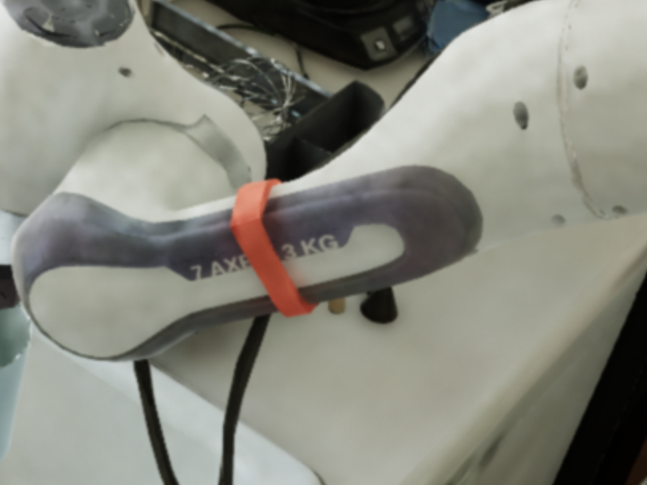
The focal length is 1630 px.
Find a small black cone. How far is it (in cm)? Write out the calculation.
Pixel: (383, 307)
Opposite edges: (361, 311), (396, 303)
Apparent span = sqrt((396 - 361)^2 + (311 - 303)^2) = 36 px
Actual span ≈ 3.3 cm
Distance from the camera = focal length * actual span / apparent span = 1630 * 3.3 / 36 = 149.4 cm
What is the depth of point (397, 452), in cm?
139.8
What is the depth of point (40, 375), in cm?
144.2
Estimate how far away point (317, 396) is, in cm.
143.0
